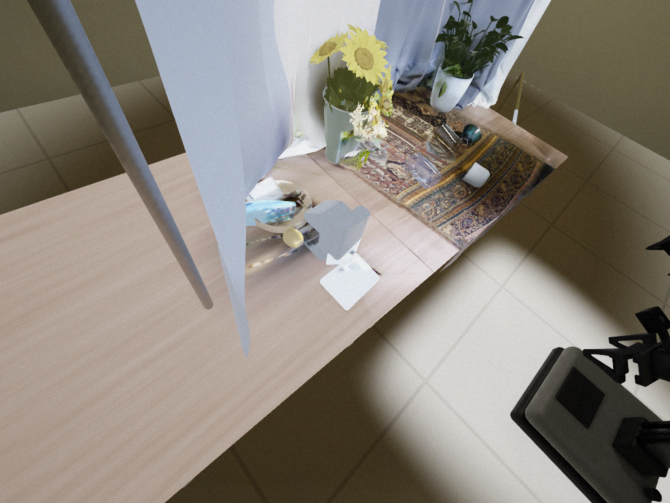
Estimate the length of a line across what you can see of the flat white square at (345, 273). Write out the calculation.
True size ≈ 13.9 cm
Edge pixels: (327, 254), (364, 294)
Size in pixels = √((364 - 327)² + (294 - 254)²) = 54 px
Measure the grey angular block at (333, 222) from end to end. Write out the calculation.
True size ≈ 16.9 cm
Edge pixels: (319, 260), (342, 201)
Size in pixels = √((342 - 319)² + (260 - 201)²) = 63 px
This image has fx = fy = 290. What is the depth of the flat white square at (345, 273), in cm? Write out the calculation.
Depth = focal length × true size / size in pixels = 290 × 13.9 / 54 = 74.6 cm
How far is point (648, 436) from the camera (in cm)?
106.5
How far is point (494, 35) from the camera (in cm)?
104.9
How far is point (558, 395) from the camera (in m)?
1.223
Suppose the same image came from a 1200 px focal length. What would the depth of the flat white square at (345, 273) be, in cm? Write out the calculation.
Depth = focal length × true size / size in pixels = 1200 × 13.9 / 54 = 308.9 cm
